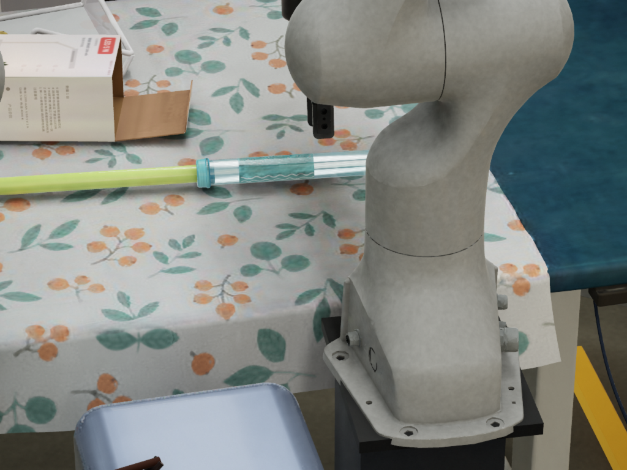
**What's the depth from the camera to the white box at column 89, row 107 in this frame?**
258 centimetres

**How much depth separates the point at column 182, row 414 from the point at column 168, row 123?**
48 centimetres

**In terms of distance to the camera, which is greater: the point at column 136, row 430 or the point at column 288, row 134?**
The point at column 288, row 134

